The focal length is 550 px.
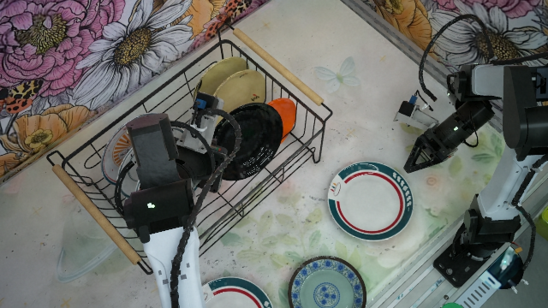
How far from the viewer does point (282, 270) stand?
1111mm

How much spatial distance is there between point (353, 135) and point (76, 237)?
63.8 cm

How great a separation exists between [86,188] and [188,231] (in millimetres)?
640

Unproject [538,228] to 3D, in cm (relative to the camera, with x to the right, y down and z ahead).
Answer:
(53.7, 15.1, 111.8)

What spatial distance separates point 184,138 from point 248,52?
586 mm

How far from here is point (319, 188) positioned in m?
1.189

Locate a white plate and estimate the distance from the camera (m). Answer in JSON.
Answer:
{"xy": [360, 206], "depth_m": 1.162}

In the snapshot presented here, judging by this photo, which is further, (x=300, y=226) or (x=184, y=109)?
(x=184, y=109)

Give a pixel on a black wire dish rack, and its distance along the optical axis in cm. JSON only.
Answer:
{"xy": [80, 195], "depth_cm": 98.8}

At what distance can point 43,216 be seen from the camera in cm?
117.5

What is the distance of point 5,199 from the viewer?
3.917ft

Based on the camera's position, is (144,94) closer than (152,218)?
No

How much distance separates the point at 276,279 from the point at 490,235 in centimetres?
42.3

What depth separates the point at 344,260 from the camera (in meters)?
1.095

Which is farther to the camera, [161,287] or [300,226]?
[300,226]

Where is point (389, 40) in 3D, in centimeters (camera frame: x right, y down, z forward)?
(29.0, -28.6, 138.6)

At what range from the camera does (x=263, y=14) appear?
55.35 inches

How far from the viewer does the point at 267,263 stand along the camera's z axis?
1.119 meters

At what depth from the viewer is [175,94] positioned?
51.36 inches
